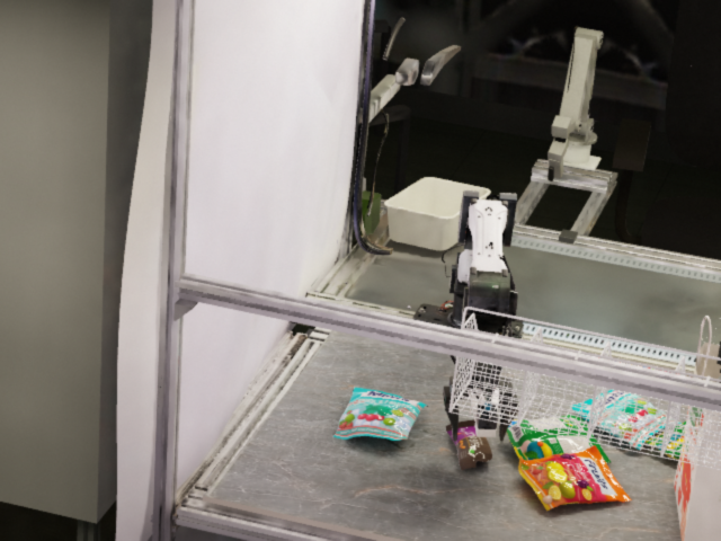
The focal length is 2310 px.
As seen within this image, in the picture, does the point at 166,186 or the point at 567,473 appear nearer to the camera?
the point at 166,186

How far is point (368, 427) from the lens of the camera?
3.90 m

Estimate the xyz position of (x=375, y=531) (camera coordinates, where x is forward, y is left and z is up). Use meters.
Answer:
(3.650, -0.024, -0.412)

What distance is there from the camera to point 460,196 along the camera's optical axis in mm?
4730

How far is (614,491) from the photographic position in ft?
12.43

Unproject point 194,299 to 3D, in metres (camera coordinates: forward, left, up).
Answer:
(3.521, 0.253, -0.044)

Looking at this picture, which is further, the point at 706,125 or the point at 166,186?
the point at 706,125

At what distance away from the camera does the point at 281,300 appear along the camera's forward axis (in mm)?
3481

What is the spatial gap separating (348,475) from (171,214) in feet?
1.94

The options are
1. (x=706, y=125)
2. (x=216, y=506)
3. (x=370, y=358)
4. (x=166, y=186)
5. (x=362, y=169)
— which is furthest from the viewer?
(x=706, y=125)

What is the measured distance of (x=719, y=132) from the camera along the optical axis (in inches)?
220.54

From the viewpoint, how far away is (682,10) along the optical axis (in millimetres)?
5539

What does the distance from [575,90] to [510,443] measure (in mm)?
1105

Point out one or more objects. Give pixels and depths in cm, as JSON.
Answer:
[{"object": "orange snack bag", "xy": [578, 476], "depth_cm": 378.7}, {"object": "teal snack bag", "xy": [370, 410], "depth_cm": 392.8}, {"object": "long white wire basket", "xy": [532, 398], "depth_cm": 343.9}]

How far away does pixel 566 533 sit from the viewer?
12.082 feet

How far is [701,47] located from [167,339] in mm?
2364

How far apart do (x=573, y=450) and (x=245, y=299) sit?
27.87 inches

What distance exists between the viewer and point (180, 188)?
345.0 centimetres
